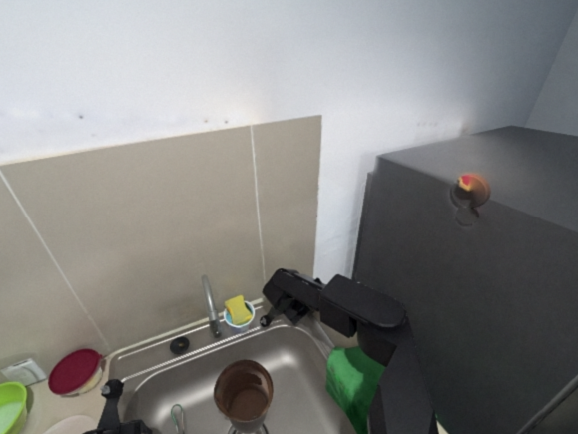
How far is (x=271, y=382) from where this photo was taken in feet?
2.277

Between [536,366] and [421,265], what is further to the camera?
[421,265]

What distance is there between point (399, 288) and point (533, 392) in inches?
12.79

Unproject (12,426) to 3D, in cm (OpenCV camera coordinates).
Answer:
(-65.1, 49.3, 54.8)

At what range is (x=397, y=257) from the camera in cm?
81.0

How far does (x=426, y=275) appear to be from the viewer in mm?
735

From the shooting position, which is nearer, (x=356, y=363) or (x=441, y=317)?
(x=441, y=317)

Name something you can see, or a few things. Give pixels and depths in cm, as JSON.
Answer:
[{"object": "brown container", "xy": [234, 396], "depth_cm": 78.8}]

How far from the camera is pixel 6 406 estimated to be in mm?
618

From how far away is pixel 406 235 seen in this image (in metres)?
0.759

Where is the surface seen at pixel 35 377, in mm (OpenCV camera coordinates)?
(-715, 452, 663)

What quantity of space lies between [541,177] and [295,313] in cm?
65.9

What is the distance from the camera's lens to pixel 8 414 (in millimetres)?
603

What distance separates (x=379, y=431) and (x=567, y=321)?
375mm

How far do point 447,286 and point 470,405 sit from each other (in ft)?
1.032

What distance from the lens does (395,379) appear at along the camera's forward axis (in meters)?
0.453

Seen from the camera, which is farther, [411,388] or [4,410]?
[4,410]

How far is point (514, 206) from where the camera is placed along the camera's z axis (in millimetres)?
530
